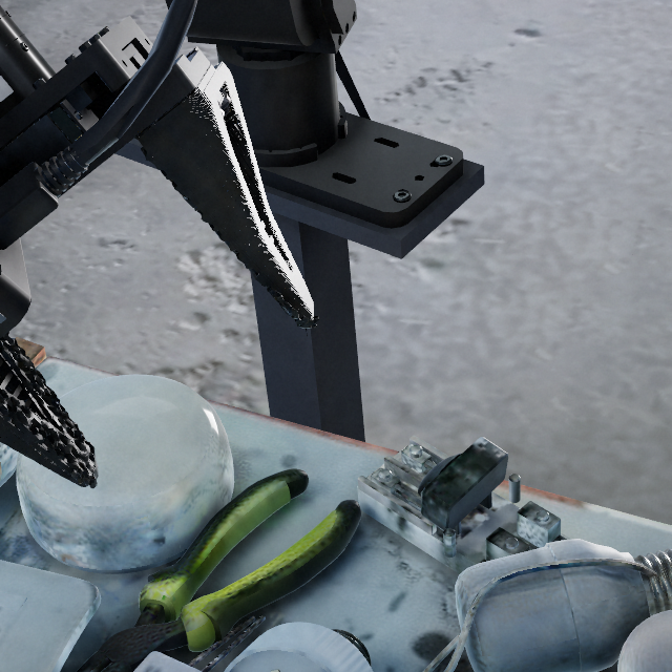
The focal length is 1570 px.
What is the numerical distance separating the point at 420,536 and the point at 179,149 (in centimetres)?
27.1

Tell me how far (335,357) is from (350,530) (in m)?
0.323

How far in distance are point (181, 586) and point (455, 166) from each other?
31.3 cm

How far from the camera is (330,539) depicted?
0.632 meters

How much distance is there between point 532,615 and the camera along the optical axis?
21.93 inches

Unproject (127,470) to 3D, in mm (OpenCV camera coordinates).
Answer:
(-84, 54, 631)

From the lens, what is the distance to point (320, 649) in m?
0.537

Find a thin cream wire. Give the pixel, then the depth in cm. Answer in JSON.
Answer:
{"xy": [551, 565], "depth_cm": 56.0}

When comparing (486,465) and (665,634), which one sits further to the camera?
(486,465)

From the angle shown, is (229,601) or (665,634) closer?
(665,634)

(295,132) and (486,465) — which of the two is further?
(295,132)

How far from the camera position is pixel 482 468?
0.620 metres

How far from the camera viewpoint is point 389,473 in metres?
0.649

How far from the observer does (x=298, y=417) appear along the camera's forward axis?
0.980 m

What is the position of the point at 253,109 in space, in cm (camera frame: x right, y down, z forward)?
(-4.4, -12.0, 82.9)

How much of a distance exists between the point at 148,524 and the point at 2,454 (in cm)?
7.8

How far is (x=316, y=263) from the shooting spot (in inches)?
35.56

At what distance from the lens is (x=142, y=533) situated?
24.85 inches
